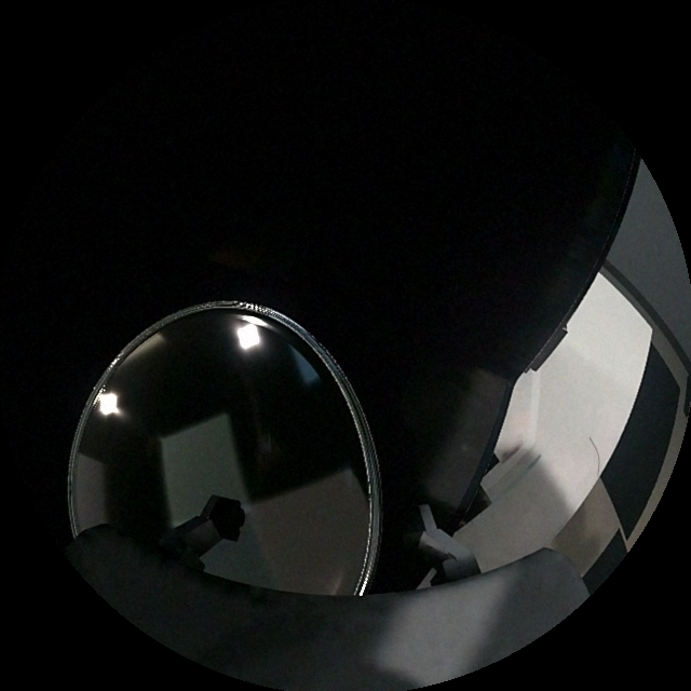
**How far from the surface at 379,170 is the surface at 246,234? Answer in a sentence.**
They're about 15.7 centimeters apart.

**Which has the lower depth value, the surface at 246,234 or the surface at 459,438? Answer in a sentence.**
The surface at 459,438 sits closer.

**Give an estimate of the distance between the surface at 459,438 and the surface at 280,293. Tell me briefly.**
Estimated: 20.0 centimeters.

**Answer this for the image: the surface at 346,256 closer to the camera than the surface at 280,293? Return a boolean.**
true

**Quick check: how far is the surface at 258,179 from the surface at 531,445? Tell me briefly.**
Best guess: 31.8 centimeters.

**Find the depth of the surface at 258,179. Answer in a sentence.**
I'd estimate 14.0 centimeters.

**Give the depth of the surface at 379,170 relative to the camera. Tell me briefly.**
9.5 centimeters from the camera.

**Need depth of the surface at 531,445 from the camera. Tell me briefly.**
Approximately 16.3 centimeters.

